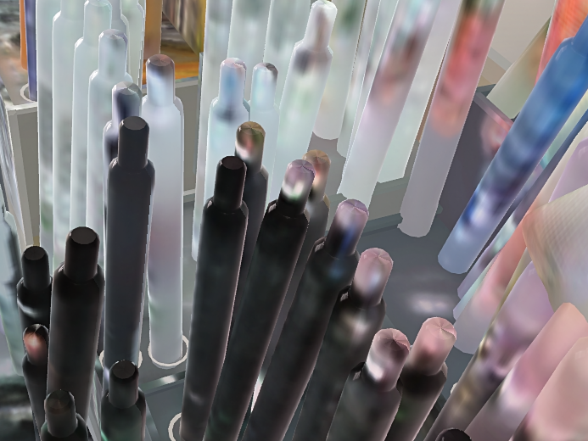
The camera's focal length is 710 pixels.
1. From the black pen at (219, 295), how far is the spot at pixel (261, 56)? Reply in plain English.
Roughly 75 mm in a straight line.
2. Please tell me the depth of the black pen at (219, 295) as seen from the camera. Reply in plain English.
Estimated at 159 mm.
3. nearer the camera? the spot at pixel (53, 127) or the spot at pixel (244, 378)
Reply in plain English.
It looks like the spot at pixel (244, 378) is nearer.
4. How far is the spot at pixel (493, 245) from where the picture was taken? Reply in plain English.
187 mm, roughly.
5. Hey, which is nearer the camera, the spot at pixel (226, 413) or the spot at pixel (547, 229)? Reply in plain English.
The spot at pixel (547, 229), it seems.
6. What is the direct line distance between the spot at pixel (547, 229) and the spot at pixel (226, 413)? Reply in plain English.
Estimated: 98 mm.
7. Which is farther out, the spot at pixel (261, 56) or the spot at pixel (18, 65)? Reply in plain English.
The spot at pixel (18, 65) sits farther back.
